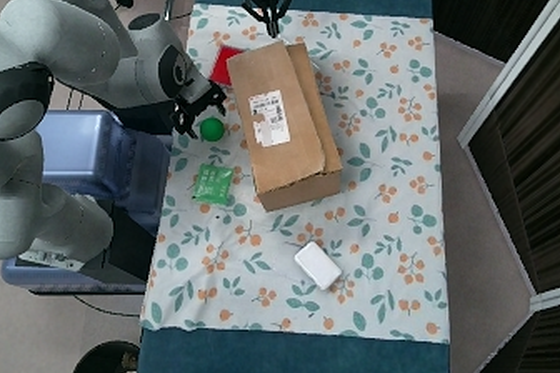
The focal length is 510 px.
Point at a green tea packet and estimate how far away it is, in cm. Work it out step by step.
Pixel: (214, 180)
Opposite edges: (208, 202), (217, 166)
Size in pixels = sqrt((217 - 208)**2 + (202 - 166)**2) = 37 px
Actual size ~ 9.6 cm
Distance = focal length * actual size / size in pixels = 510 * 9.6 / 37 = 132.3 cm
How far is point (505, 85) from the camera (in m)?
1.682
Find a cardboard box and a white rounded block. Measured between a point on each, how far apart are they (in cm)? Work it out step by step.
Cardboard box: pixel (285, 117), depth ~ 115.4 cm
White rounded block: pixel (315, 263), depth ~ 119.9 cm
Difference in the image plane ~ 34.8 cm
Depth difference = 119.9 - 115.4 = 4.5 cm
Straight-line distance = sqrt(difference in the image plane**2 + depth difference**2) = sqrt(34.8**2 + 4.5**2) = 35.1 cm
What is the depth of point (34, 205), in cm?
90.1
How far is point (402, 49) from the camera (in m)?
1.435
